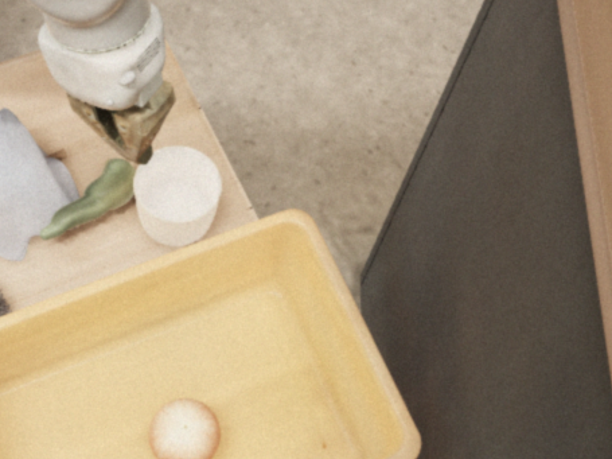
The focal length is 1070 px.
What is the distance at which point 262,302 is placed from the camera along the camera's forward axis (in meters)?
1.196

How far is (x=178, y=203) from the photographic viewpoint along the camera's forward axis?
4.046ft

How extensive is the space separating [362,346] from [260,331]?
16.3cm

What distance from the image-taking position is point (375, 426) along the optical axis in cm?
108.1

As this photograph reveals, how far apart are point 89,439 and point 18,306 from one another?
16.9cm

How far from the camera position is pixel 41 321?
3.400ft

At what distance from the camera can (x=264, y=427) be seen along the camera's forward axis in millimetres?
1136

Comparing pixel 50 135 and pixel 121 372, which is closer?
pixel 121 372

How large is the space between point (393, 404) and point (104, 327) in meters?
0.310

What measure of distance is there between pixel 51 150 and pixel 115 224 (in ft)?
0.397

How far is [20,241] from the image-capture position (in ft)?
3.884

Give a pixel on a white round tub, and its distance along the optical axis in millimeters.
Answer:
(167,216), 1225 millimeters

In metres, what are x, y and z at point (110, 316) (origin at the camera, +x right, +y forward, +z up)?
(-0.200, 1.097, -0.089)

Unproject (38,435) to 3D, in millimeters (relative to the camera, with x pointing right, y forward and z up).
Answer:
(-275, 1102, -211)

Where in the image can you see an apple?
(178, 435)

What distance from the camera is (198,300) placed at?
45.53 inches

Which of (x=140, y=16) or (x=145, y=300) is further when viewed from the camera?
(x=145, y=300)

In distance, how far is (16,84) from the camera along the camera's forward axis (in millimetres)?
1276

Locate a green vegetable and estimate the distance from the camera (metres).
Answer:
(116, 177), 1.192 metres

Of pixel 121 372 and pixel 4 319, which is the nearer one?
pixel 4 319
